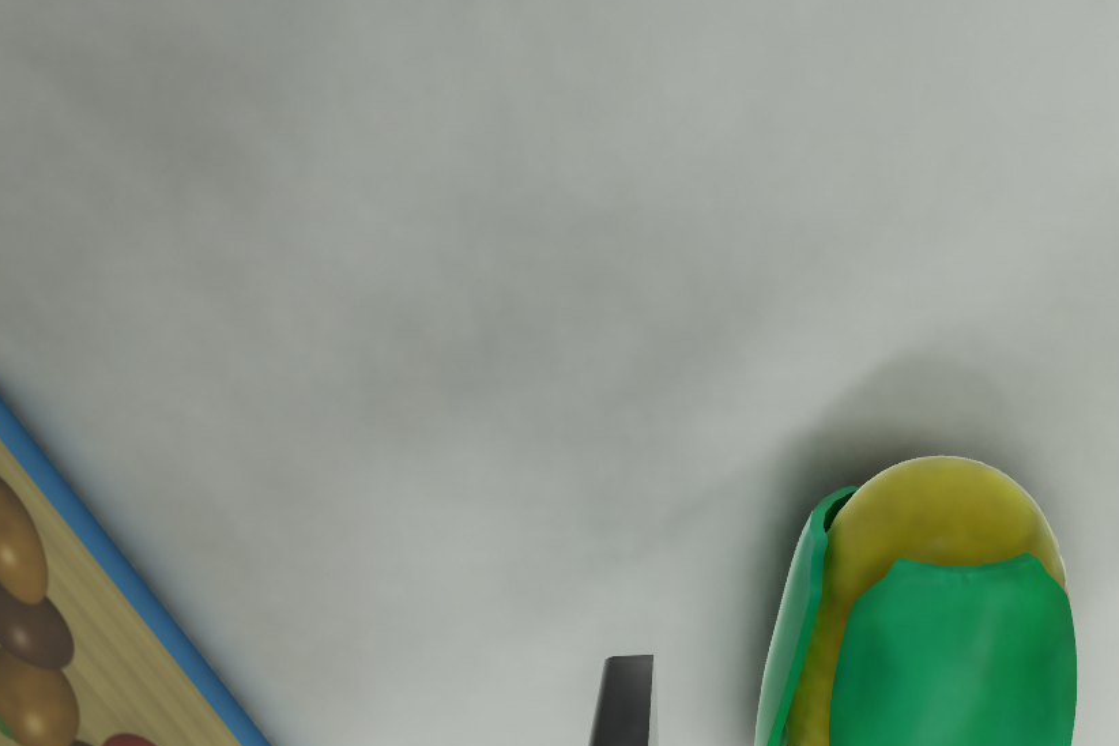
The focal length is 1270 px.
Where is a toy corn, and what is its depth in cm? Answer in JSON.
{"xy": [952, 596], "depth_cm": 15.6}
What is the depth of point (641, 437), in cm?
18.6
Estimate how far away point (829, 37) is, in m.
0.158
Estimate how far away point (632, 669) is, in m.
0.158
